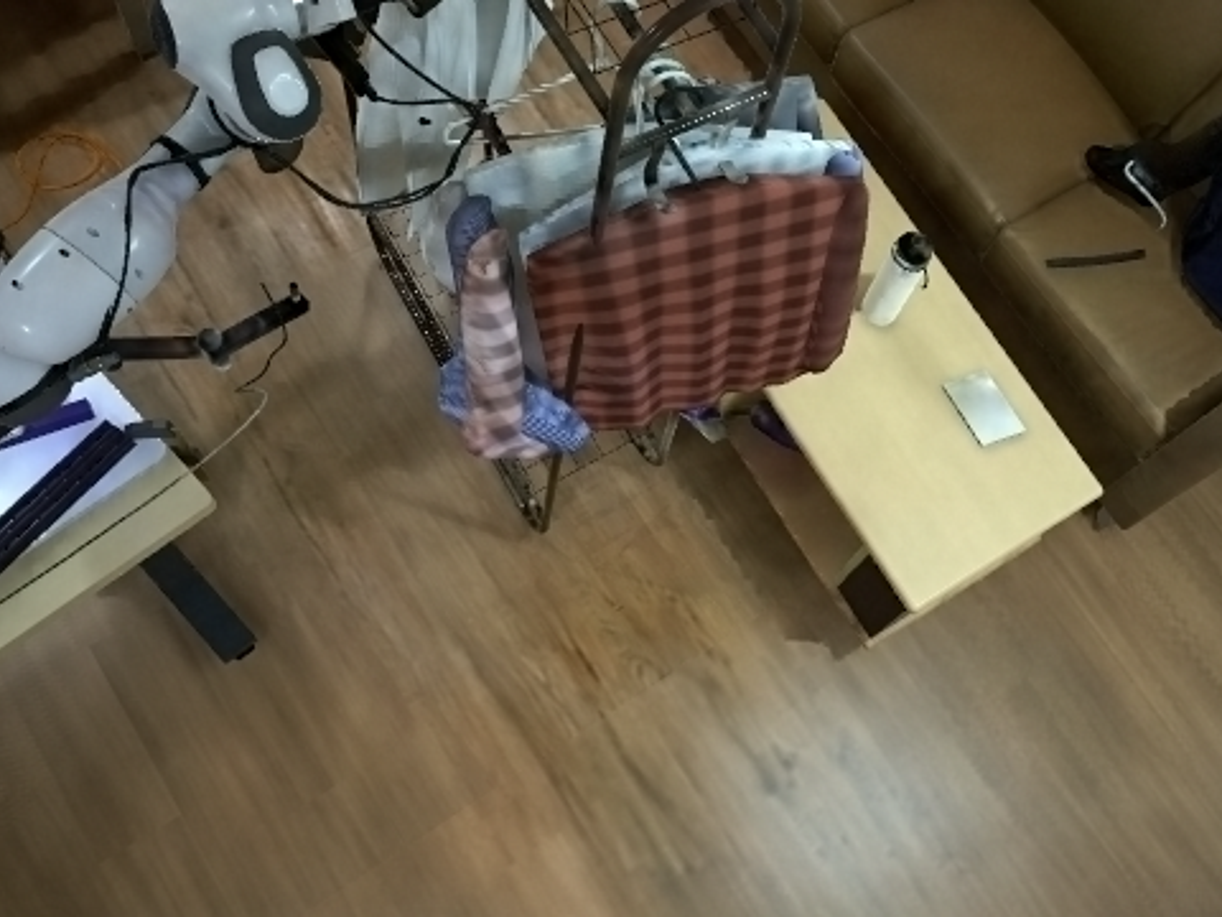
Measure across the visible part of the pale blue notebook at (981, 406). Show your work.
Physical size ≈ 14.8 cm
Edge pixels: (962, 377), (1002, 437)
Size in pixels = √((1002 - 962)² + (437 - 377)²) = 72 px
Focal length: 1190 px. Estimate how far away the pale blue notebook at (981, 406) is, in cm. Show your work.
Distance = focal length · physical size / size in pixels = 1190 · 14.8 / 72 = 244.6 cm
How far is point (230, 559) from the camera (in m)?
2.44
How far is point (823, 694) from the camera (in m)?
2.61
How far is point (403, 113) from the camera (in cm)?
170.8
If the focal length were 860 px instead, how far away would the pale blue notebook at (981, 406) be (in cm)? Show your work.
Distance = focal length · physical size / size in pixels = 860 · 14.8 / 72 = 176.8 cm
